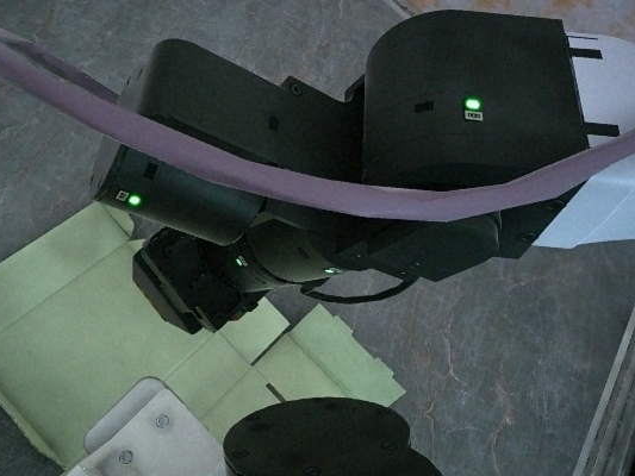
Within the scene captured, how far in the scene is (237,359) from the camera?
1.477ft

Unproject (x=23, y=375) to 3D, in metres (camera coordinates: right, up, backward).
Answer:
(-0.199, -0.093, -0.387)

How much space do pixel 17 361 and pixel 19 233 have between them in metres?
0.097

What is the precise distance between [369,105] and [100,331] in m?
0.298

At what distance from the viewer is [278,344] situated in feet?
1.539

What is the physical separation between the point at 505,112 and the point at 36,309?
0.355m

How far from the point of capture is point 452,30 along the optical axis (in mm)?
199

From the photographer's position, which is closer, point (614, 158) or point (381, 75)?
point (614, 158)

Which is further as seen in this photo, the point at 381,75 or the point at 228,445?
the point at 381,75

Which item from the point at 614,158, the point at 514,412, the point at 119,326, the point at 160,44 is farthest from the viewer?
the point at 514,412

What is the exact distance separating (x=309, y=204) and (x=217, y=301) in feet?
0.719

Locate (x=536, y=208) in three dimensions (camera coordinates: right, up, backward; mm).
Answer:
(71, 9, -192)

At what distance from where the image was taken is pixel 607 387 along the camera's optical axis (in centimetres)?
60.9

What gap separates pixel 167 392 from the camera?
25.0 cm

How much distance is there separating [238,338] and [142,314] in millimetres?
76

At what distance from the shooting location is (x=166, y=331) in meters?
0.438

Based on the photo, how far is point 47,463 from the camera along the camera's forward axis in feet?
1.227

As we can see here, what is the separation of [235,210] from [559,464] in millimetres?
444

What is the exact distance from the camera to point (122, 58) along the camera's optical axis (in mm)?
528

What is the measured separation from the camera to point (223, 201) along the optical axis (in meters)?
0.218

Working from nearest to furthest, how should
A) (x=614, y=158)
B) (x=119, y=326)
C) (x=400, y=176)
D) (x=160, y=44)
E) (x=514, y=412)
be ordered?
(x=614, y=158) < (x=400, y=176) < (x=160, y=44) < (x=119, y=326) < (x=514, y=412)

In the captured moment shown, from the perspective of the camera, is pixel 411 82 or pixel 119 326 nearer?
pixel 411 82

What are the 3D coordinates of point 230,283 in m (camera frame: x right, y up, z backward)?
(-0.048, -0.025, -0.317)
